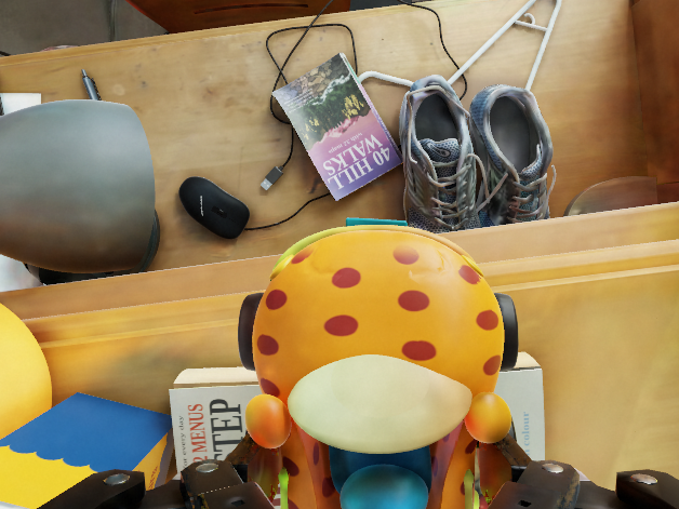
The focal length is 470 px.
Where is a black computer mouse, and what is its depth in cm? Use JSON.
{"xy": [231, 210], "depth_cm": 63.1}
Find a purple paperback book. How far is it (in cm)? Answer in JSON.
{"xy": [325, 93], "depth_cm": 62.5}
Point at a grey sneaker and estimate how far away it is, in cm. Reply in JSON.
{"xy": [435, 109], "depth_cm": 62.2}
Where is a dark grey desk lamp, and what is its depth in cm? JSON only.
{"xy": [100, 190], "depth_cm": 29.0}
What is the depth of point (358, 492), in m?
0.138
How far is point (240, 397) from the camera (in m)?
0.219
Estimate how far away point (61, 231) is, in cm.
28.7
